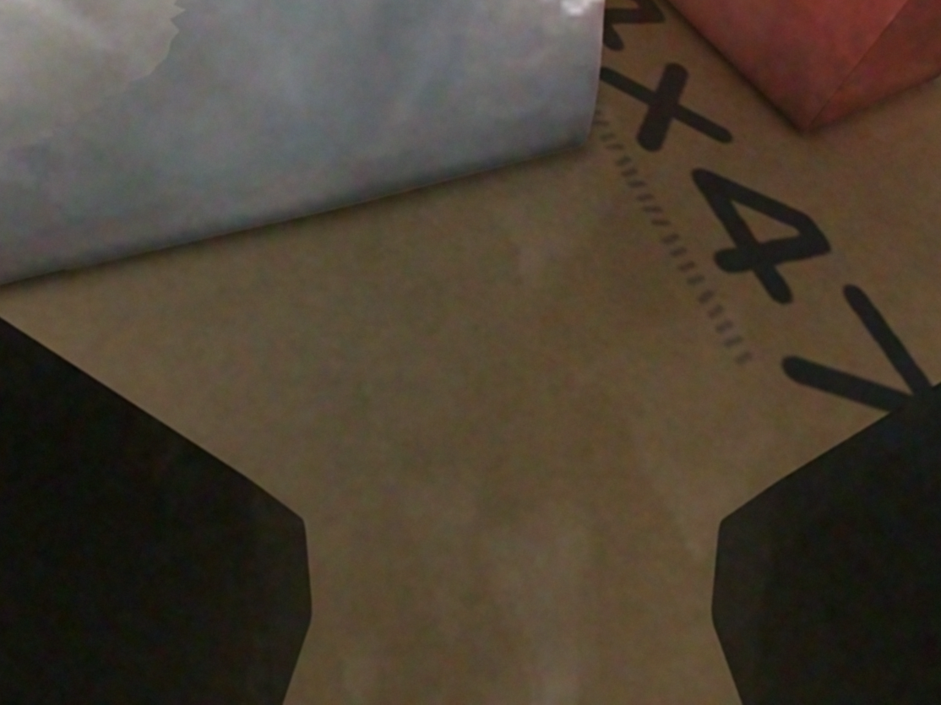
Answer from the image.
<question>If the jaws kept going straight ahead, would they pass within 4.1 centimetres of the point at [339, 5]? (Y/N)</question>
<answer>N.</answer>
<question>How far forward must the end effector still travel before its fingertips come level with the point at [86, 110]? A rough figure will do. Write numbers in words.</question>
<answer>Ten centimetres.</answer>
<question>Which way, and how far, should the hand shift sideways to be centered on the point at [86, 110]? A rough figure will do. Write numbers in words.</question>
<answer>Left nine centimetres.</answer>
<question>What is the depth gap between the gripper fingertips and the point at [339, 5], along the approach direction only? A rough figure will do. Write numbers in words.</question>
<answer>Twelve centimetres.</answer>
